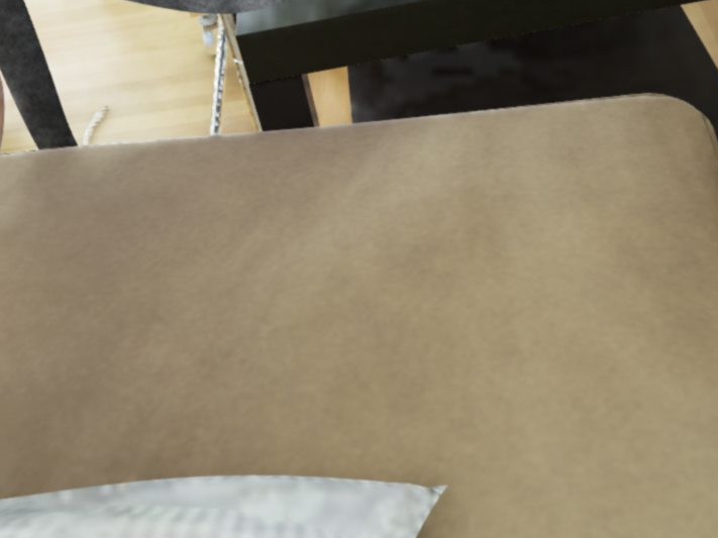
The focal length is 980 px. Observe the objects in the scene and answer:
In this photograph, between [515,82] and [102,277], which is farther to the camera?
[515,82]

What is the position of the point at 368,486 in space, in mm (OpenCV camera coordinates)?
(4, 96, 429)

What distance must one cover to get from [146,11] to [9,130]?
0.408 metres

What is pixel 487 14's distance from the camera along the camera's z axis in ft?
2.877

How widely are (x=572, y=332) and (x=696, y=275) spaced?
89mm

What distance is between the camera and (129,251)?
67.2 centimetres

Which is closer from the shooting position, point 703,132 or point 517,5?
point 703,132

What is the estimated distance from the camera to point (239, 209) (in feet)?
2.266

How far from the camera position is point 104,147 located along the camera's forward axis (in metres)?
0.796

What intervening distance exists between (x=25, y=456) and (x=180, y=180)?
0.259 m

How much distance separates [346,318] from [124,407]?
0.140 metres

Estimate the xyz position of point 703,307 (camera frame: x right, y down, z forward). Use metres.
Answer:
(0.198, 0.022, 0.559)

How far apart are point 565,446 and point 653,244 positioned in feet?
0.545

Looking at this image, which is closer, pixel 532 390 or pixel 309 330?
pixel 532 390

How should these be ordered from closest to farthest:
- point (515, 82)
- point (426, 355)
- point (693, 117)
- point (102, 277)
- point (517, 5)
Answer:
point (426, 355)
point (102, 277)
point (693, 117)
point (517, 5)
point (515, 82)

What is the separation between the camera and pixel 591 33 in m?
1.205

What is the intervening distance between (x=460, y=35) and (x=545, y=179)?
27.3 centimetres

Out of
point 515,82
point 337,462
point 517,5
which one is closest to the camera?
point 337,462

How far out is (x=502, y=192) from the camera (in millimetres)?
658

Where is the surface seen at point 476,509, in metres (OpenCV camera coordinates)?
(0.058, 0.120, 0.479)

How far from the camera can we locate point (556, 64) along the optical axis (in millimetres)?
1171

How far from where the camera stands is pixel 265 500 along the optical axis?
392 millimetres

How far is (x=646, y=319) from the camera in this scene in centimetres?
55.6
